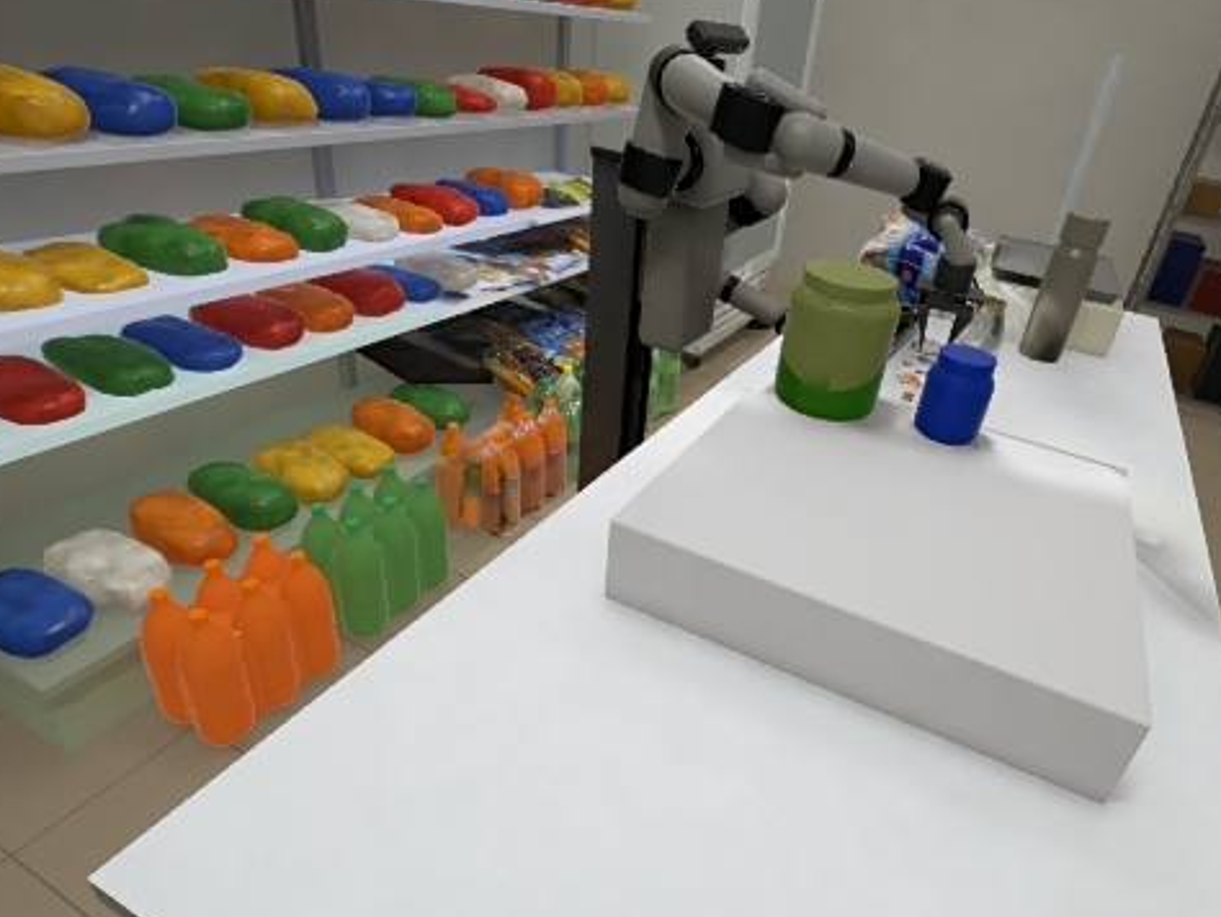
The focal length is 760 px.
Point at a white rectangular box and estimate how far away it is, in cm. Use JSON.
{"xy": [1039, 655], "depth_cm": 54.7}
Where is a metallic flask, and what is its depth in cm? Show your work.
Location: (1060, 310)
Opposite edges: (1037, 360), (1090, 211)
Size in pixels = √((1090 - 1037)² + (360 - 211)²) = 158 px
Real size ≈ 25.4 cm
Depth = focal length × real size / size in pixels = 760 × 25.4 / 158 = 122.2 cm
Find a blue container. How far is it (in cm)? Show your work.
Location: (938, 415)
Opposite edges: (940, 442), (972, 345)
Size in pixels = √((972 - 940)² + (442 - 345)²) = 102 px
Real size ≈ 10.8 cm
Depth = focal length × real size / size in pixels = 760 × 10.8 / 102 = 80.5 cm
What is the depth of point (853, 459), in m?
0.762
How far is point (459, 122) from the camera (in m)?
2.147
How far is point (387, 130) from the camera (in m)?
1.932
